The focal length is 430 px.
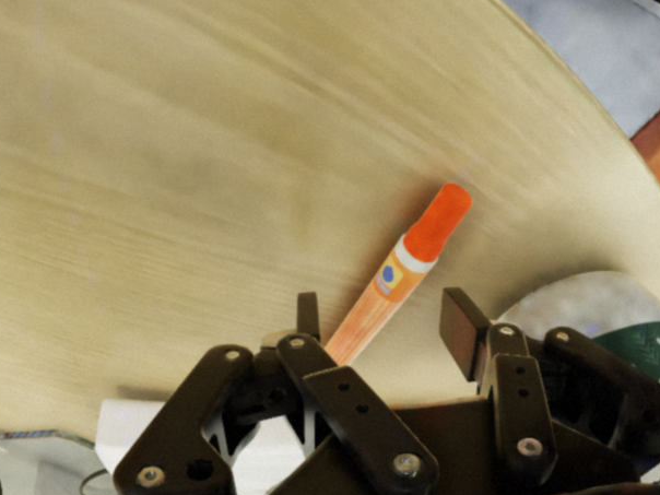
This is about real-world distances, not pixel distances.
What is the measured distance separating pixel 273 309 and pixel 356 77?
11.7 centimetres

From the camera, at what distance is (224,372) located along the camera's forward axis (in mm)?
104

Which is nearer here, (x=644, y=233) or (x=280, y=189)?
(x=280, y=189)

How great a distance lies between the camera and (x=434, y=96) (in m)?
0.119

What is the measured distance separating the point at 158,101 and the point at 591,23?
561mm

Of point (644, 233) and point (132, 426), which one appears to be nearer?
point (644, 233)

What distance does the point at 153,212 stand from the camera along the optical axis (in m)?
0.145

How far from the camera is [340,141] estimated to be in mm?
130

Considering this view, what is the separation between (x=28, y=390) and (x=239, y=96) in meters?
0.303

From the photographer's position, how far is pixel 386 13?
100 millimetres

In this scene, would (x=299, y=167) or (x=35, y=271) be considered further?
(x=35, y=271)

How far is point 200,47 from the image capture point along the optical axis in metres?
0.103

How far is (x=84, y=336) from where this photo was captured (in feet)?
0.675

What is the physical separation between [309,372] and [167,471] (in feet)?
0.148

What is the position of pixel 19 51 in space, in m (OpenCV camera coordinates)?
(-0.090, -0.058, 0.092)

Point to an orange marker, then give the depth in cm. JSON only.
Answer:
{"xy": [352, 336], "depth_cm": 18.9}

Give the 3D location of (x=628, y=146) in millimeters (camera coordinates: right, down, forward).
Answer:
(115, -39, 134)

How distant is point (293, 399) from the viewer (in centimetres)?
11.8
